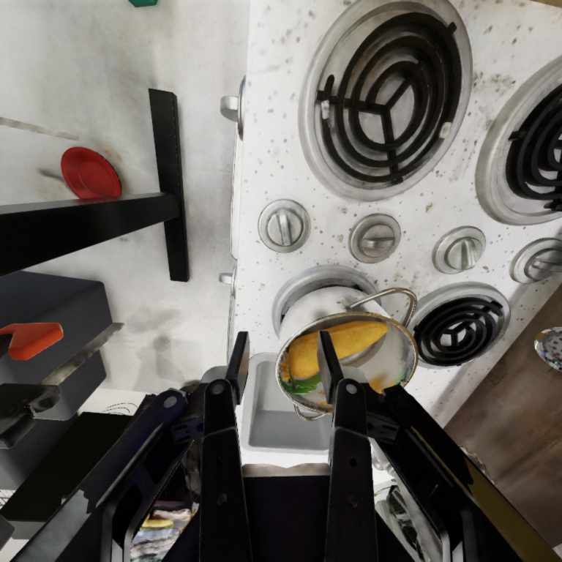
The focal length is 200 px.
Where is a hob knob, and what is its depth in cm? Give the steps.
Location: (279, 225)
Opposite edges: (284, 209), (284, 245)
Size in the image = 245 − 209 = 36 px
Actual size ≈ 3.3 cm
Depth = focal length × actual size ÷ size in the image = 200 × 3.3 ÷ 36 = 18.3 cm
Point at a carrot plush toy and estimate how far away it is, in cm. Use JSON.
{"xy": [299, 364], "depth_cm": 20.8}
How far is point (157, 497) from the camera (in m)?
0.081
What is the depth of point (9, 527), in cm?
22.3
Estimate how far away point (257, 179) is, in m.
0.189
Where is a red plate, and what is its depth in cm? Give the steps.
Location: (94, 171)
Opposite edges: (62, 174), (114, 169)
Size in the image = √((114 − 62)² + (174 − 169)²) = 52 px
Actual size ≈ 17.3 cm
Depth = focal length × actual size ÷ size in the image = 200 × 17.3 ÷ 52 = 66.5 cm
